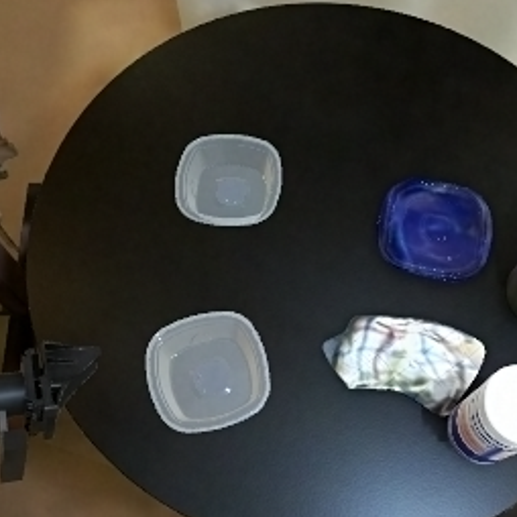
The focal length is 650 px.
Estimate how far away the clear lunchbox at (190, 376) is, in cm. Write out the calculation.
True size ≈ 18.0 cm
Opposite edges: (150, 390), (264, 352)
Apparent size = sqrt((264 - 150)^2 + (390 - 352)^2) = 120 px
Distance = focal length * true size / apparent size = 650 * 18.0 / 120 = 97.5 cm
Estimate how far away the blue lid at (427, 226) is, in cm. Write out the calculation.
True size ≈ 19.7 cm
Opposite edges: (379, 216), (490, 239)
Apparent size = sqrt((490 - 379)^2 + (239 - 216)^2) = 113 px
Distance = focal length * true size / apparent size = 650 * 19.7 / 113 = 113.3 cm
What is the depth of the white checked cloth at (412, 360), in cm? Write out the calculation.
True size ≈ 23.5 cm
Opposite edges: (334, 337), (474, 379)
Apparent size = sqrt((474 - 334)^2 + (379 - 337)^2) = 146 px
Distance = focal length * true size / apparent size = 650 * 23.5 / 146 = 104.6 cm
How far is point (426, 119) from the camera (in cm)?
125.7
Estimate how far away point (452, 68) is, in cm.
130.6
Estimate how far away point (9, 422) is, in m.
1.574
